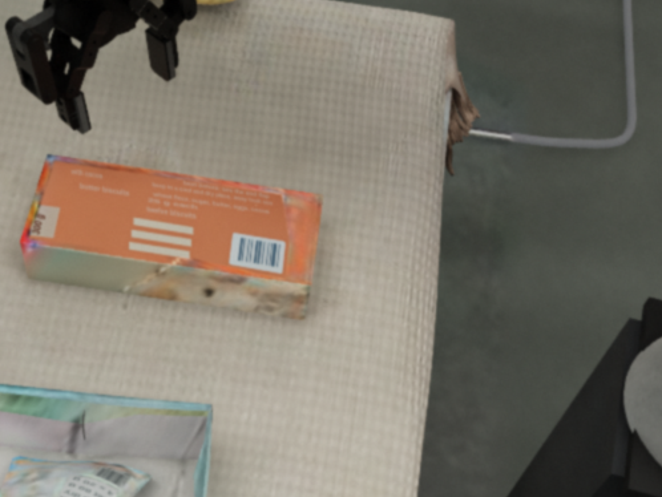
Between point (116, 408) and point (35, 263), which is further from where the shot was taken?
Point (35, 263) is the more distant one.
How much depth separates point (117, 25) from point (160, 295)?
By about 12.4 cm.
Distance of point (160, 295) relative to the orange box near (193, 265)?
Around 5.5 cm, point to point.
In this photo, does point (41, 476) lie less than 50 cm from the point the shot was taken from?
no
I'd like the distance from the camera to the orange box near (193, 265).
It's about 87.3 cm away.
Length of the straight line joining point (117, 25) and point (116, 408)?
Just about 25.7 cm.
